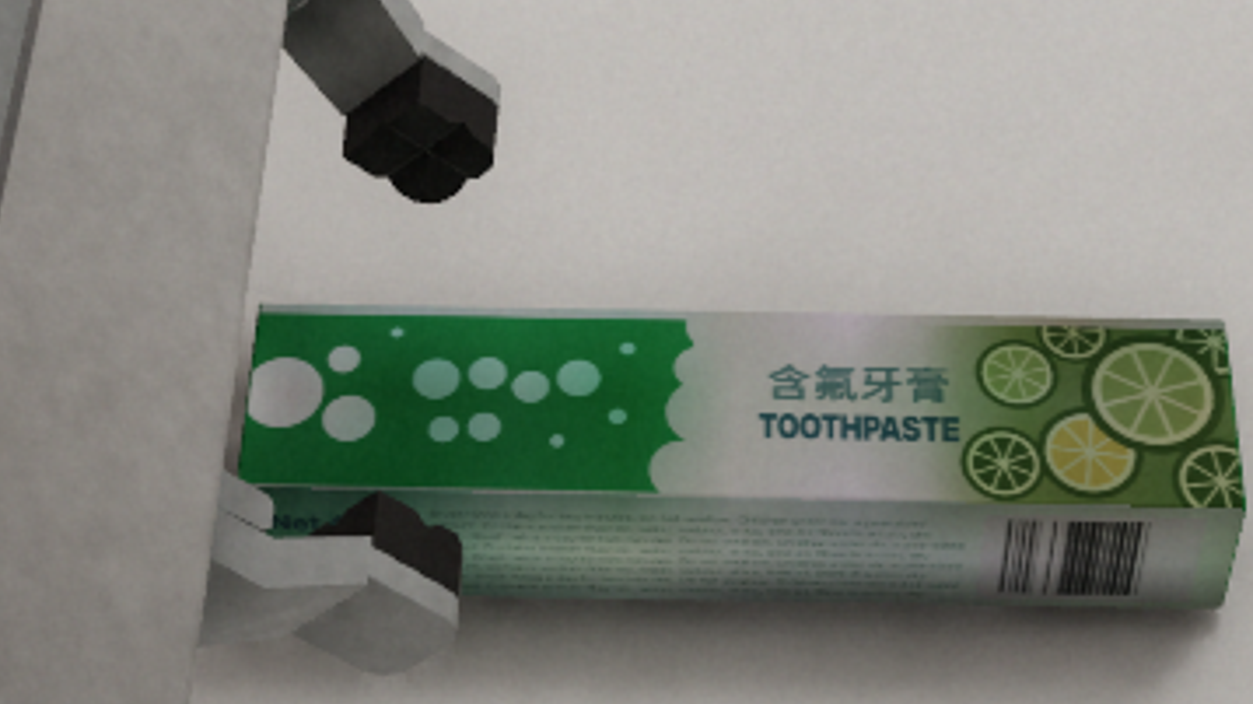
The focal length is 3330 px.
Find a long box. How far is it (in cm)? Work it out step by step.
Location: (617, 429)
Opposite edges: (241, 447), (1242, 464)
Apparent size = √((1242 − 241)² + (464 − 447)²) = 1001 px
Real size ≈ 14.1 cm
Depth = focal length × real size ÷ apparent size = 3330 × 14.1 ÷ 1001 = 46.9 cm
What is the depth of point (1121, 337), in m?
0.48
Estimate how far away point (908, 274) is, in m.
0.53
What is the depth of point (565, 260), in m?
0.53
